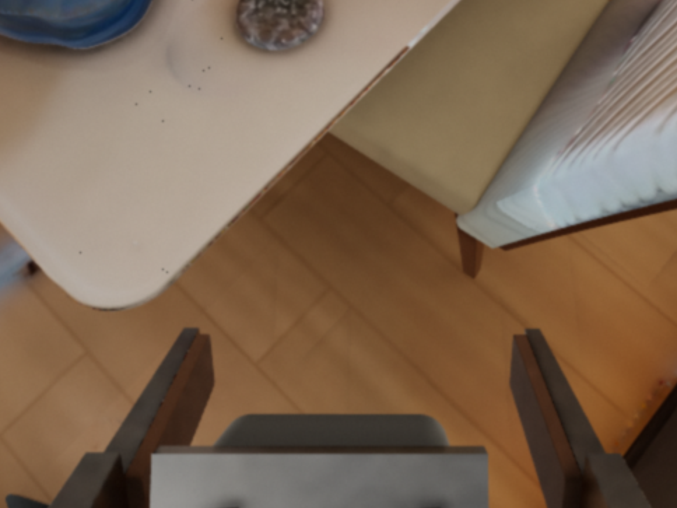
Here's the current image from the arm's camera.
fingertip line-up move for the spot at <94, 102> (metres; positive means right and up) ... [-0.20, 0.00]
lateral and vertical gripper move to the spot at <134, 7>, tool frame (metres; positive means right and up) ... [-0.17, 0.07]
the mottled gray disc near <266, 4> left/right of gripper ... left
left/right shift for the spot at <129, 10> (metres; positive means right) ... -0.18
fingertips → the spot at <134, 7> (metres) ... 0.38
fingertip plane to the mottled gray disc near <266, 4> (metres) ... 0.35
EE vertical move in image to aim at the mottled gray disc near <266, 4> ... up
